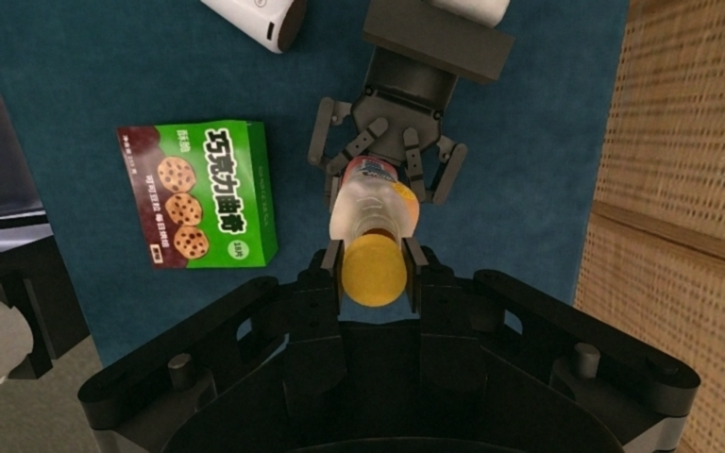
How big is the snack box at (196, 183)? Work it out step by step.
Actual size ≈ 16.0 cm
Opposite edges: (189, 123), (206, 266)
Apparent size = √((206 - 189)² + (266 - 123)²) = 144 px
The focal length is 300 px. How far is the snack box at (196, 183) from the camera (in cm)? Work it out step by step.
Depth = focal length × actual size / apparent size = 300 × 16.0 / 144 = 33.3 cm
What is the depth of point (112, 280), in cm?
42.9
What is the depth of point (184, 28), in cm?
33.3
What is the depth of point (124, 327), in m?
0.45
